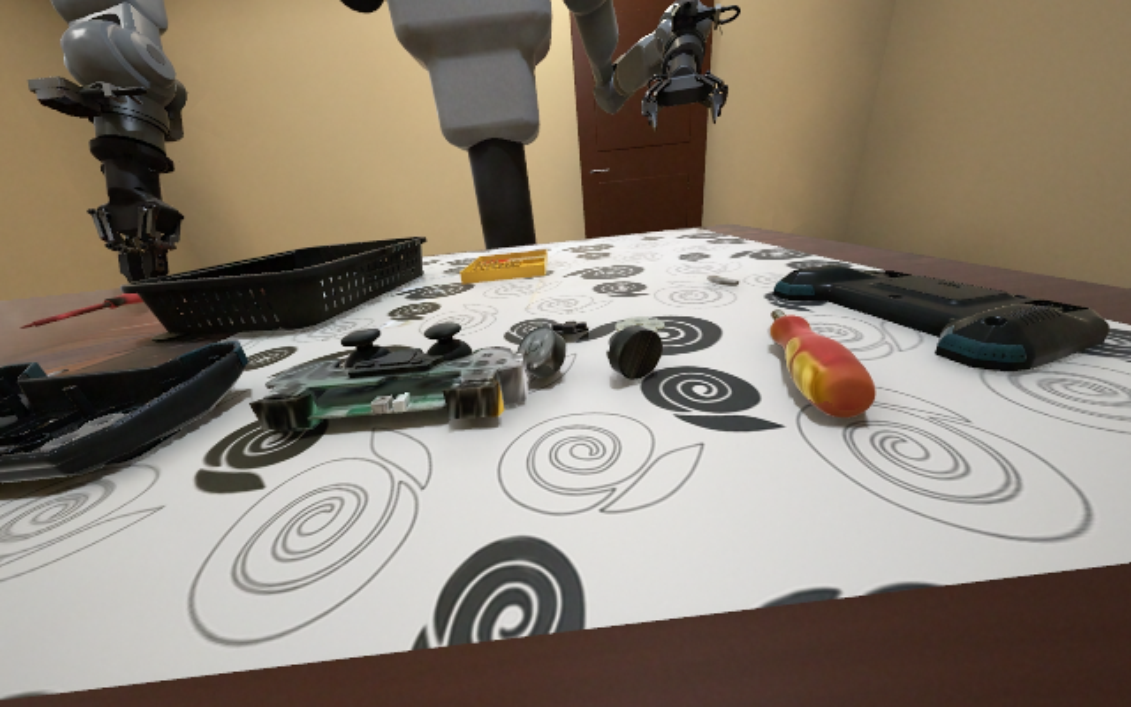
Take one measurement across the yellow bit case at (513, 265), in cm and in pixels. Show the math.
Actual size ≈ 12.5 cm
Edges: (461, 271), (547, 262)
Apparent size = √((547 − 461)² + (271 − 262)²) = 86 px
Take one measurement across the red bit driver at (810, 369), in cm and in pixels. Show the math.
Actual size ≈ 2.4 cm
Edges: (795, 385), (837, 343)
Apparent size = √((837 − 795)² + (385 − 343)²) = 59 px
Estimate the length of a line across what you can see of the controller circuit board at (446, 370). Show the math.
Actual size ≈ 14.8 cm
Edges: (265, 384), (563, 362)
Apparent size = √((563 − 265)² + (384 − 362)²) = 299 px
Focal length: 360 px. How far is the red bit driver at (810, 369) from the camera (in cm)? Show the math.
Depth = focal length × actual size ÷ apparent size = 360 × 2.4 ÷ 59 = 14.6 cm
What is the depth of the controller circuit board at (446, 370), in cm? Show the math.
Depth = focal length × actual size ÷ apparent size = 360 × 14.8 ÷ 299 = 17.8 cm
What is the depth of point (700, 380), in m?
0.18
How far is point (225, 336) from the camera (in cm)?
34.1
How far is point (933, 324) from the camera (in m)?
0.20
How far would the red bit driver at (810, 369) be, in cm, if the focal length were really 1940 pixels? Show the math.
Depth = focal length × actual size ÷ apparent size = 1940 × 2.4 ÷ 59 = 78.9 cm
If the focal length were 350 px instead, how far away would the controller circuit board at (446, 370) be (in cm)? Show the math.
Depth = focal length × actual size ÷ apparent size = 350 × 14.8 ÷ 299 = 17.3 cm
